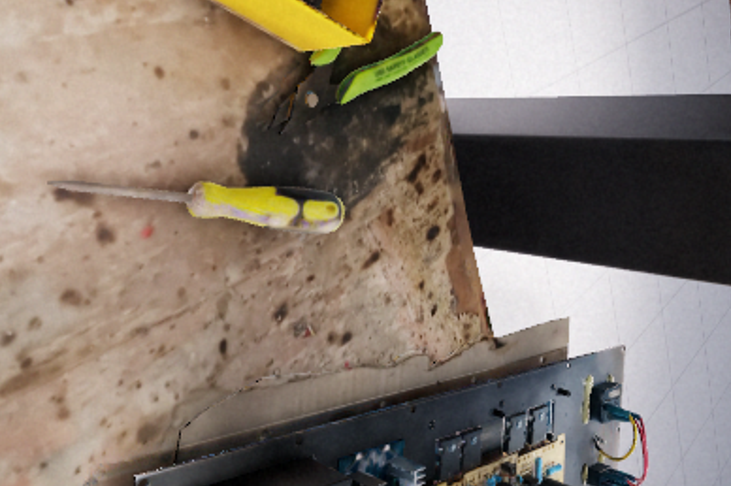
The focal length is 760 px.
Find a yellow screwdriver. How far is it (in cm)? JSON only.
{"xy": [292, 215], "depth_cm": 39.7}
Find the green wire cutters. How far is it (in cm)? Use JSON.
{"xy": [389, 70], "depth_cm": 45.3}
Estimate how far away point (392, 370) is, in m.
0.489
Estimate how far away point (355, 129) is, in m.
0.452
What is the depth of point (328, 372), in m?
0.449
